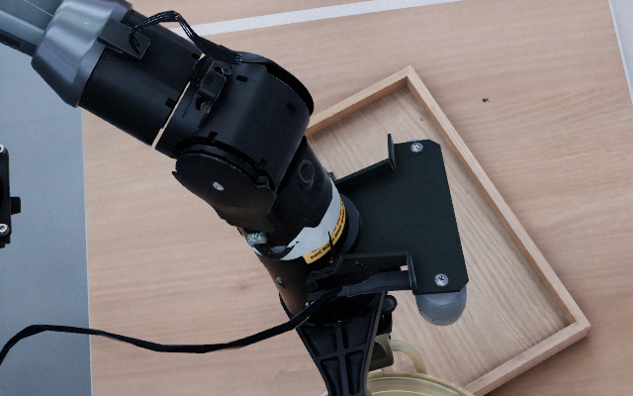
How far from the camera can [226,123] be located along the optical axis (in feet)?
2.068

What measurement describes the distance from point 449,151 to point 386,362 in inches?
9.87

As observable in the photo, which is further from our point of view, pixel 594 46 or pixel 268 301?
pixel 594 46

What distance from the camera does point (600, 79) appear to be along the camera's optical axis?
105.2cm

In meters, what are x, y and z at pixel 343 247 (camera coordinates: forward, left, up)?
(0.713, -0.015, -0.028)

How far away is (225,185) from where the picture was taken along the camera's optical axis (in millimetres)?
642

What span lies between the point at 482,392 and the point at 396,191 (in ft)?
0.838

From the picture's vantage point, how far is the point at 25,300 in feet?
5.911

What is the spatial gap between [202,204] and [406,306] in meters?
0.186

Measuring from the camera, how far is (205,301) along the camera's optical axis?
99.1 cm

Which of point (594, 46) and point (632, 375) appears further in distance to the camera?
point (594, 46)

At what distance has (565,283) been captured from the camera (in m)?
0.979

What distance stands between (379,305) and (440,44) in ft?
1.270

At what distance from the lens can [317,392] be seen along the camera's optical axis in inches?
37.57

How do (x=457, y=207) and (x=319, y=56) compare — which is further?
(x=319, y=56)

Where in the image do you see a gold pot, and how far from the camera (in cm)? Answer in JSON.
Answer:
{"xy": [398, 344], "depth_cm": 82.4}

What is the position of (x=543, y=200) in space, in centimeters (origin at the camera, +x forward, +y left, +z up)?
(100.9, -17.8, -0.2)

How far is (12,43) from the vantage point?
0.640m
